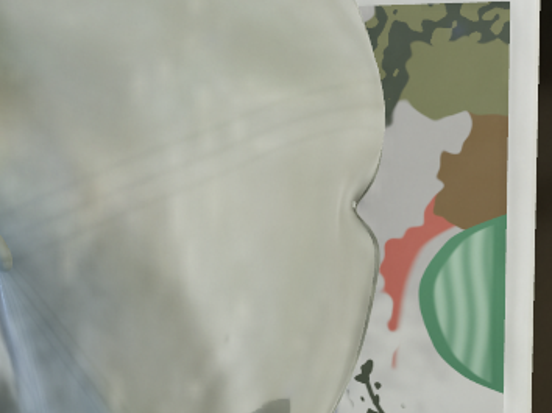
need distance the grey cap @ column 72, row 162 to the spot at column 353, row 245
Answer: That's roughly 7 centimeters.
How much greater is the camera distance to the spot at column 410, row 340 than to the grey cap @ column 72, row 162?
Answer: That's about 24 centimeters.
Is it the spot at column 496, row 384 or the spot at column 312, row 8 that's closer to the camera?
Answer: The spot at column 312, row 8 is in front.
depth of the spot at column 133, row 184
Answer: Looks like 15 centimeters.
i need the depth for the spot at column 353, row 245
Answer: That's 20 centimeters.
